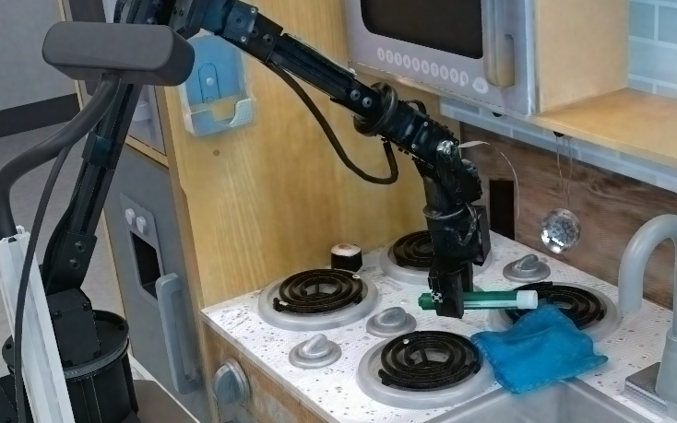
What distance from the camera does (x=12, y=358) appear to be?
0.833 m

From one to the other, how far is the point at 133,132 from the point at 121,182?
0.364 ft

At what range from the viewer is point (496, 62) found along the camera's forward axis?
97.6 centimetres

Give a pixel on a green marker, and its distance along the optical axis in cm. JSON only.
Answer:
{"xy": [518, 298], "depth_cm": 100.8}

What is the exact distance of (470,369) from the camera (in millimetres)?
1008

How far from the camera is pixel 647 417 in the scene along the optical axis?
93.5cm

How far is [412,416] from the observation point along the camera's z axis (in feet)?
3.195

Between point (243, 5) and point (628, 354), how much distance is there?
1.703 feet

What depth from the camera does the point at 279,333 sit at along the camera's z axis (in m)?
1.149

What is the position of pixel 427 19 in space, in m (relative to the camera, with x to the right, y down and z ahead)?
(0.091, -0.195, 1.097)

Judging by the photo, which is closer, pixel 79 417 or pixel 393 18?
pixel 79 417

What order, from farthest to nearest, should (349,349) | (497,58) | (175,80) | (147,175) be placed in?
1. (147,175)
2. (349,349)
3. (497,58)
4. (175,80)

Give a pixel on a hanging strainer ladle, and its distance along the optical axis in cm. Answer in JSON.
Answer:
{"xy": [555, 250], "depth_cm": 116.9}

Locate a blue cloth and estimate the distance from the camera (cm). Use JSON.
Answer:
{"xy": [522, 358], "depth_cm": 101.8}

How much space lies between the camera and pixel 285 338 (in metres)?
1.136

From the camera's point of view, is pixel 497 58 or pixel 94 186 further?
pixel 497 58

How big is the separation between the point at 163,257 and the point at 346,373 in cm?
32.8

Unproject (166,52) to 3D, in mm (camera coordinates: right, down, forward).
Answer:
(-93, -86, 586)

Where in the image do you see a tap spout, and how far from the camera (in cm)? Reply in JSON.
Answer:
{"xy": [628, 298], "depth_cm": 85.5}

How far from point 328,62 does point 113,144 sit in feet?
0.622

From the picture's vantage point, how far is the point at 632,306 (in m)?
0.857
